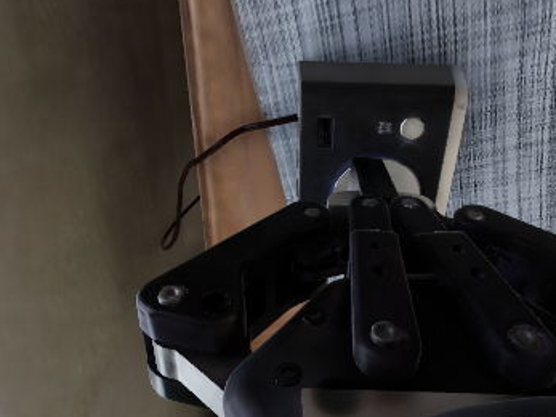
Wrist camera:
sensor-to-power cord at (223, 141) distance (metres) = 0.235
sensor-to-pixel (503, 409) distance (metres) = 0.042
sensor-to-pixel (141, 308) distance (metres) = 0.090
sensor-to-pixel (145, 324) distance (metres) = 0.091
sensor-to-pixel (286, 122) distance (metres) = 0.230
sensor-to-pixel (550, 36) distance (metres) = 0.208
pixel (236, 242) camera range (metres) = 0.108
